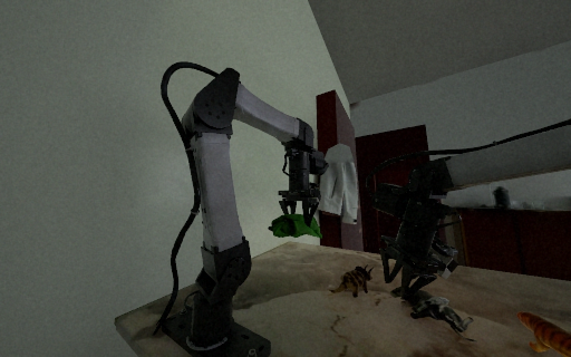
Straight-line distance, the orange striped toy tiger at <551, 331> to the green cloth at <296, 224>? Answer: A straight line from the orange striped toy tiger at <551, 331> to the green cloth at <296, 224> would be 38.9 cm long.
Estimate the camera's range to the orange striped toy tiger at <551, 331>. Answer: Along the camera's viewing axis, the orange striped toy tiger at <551, 331> is 22.8 cm out.
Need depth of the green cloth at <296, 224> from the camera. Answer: Seen from the camera, the green cloth at <296, 224> lies at a depth of 37.9 cm.
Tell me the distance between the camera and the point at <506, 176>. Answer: The depth of the point at <506, 176> is 24.9 cm.
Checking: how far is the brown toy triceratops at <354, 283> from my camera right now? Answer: From the viewpoint of this photo, the brown toy triceratops at <354, 283> are 38.8 cm away.
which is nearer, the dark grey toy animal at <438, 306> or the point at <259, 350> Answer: In this photo, of the dark grey toy animal at <438, 306> and the point at <259, 350>, the one closer to the camera is the point at <259, 350>.
